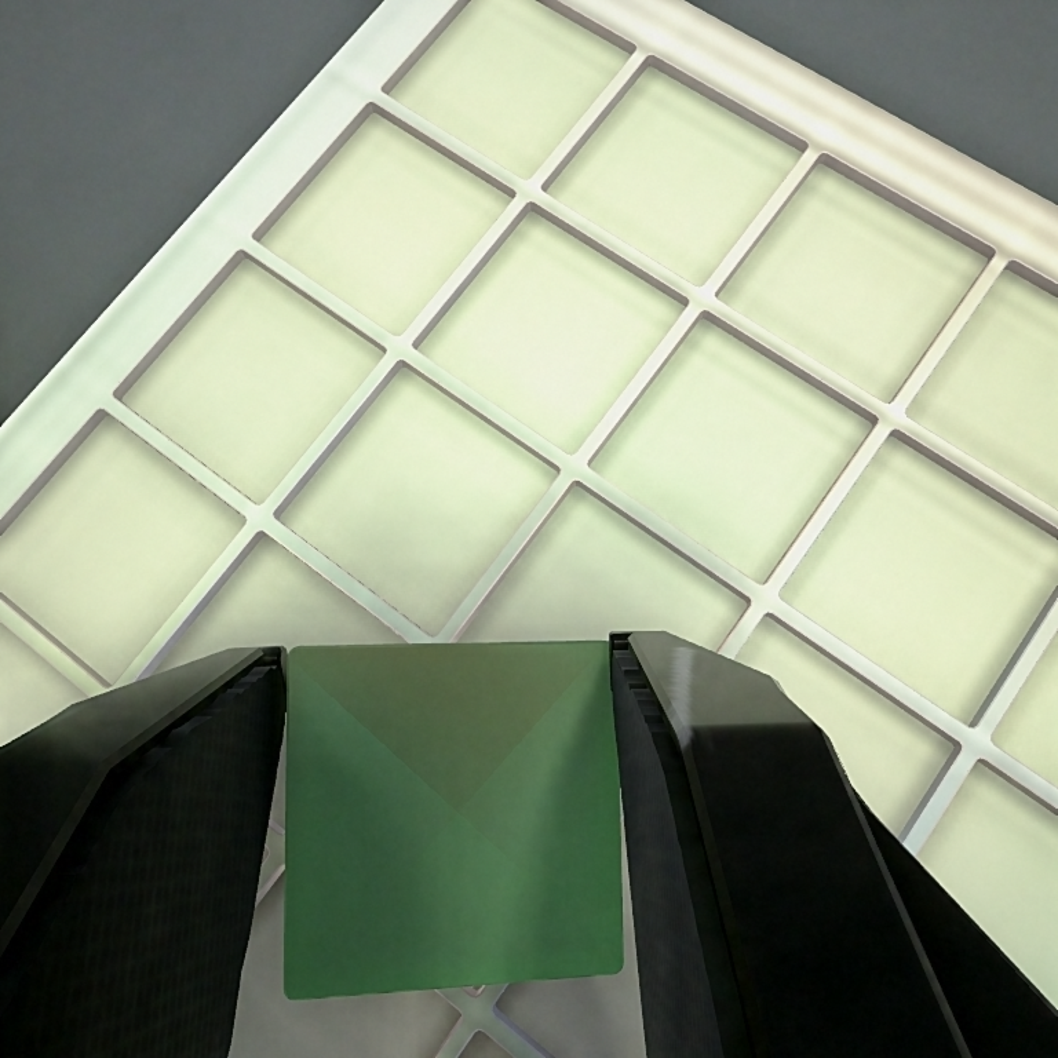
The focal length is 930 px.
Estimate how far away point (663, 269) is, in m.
0.130
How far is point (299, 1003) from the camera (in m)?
0.111
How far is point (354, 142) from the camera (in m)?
0.141
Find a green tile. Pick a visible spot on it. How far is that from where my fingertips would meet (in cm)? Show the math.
Where the fingertips would meet: pixel (458, 673), depth ≈ 7.9 cm
Green tile: pixel (464, 835), depth ≈ 7.4 cm
Ahead = object depth − fingertip depth = 7.4 − 7.9 = -0.5 cm
Right of the fingertips ≈ 0.1 cm
Down from the fingertips ≈ 1.2 cm
Distance = √(ahead² + right² + down²) = √((-0.5)² + 0.1² + 1.2²) = 1.3 cm
